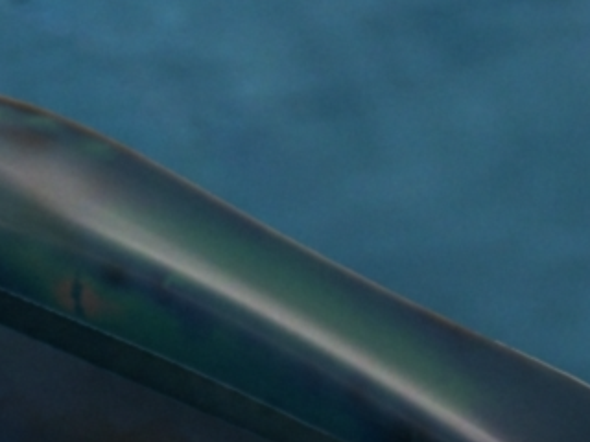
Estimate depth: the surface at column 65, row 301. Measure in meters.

~0.502 m

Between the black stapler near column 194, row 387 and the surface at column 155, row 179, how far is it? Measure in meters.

~0.029 m

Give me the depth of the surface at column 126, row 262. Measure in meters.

~0.498 m

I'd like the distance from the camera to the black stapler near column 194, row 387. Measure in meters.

~0.510 m

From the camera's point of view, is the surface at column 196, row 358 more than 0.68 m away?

No

